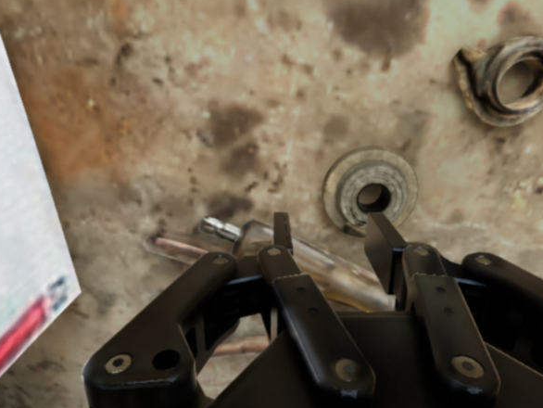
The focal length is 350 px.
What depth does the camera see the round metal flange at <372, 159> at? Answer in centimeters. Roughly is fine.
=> 21
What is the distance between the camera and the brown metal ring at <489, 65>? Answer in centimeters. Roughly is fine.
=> 19
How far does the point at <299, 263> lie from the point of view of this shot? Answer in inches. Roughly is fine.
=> 8
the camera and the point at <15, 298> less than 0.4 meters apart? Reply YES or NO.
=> YES
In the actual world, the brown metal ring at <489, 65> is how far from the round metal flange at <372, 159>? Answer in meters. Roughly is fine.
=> 0.08
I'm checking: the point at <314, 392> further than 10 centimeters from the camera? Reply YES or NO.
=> NO
